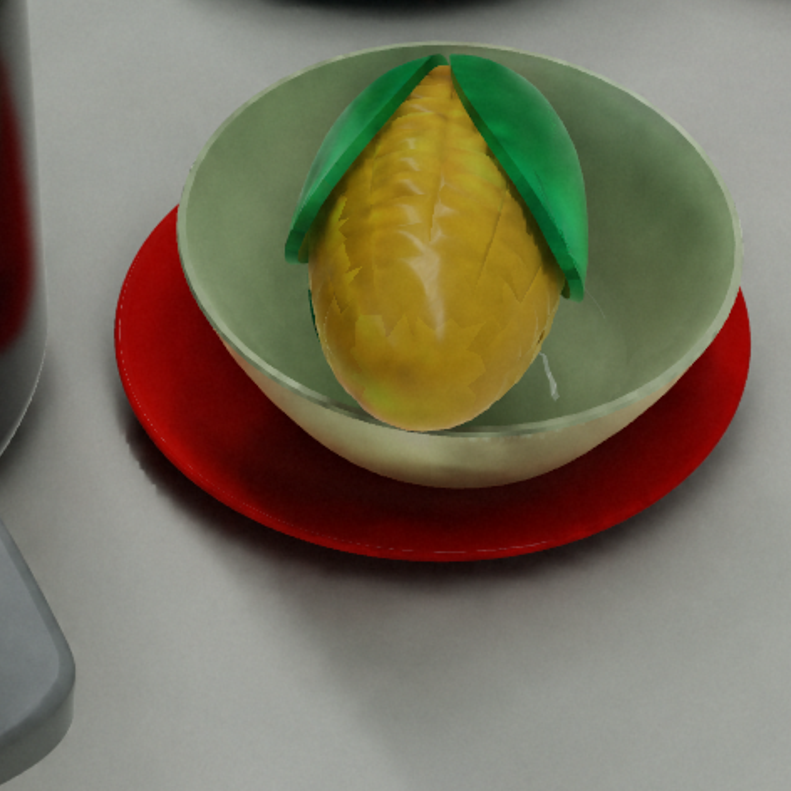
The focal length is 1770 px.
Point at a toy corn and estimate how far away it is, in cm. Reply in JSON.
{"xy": [416, 166], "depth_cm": 22.8}
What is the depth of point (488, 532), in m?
0.251
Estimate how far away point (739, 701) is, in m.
0.245
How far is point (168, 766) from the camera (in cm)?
23.1
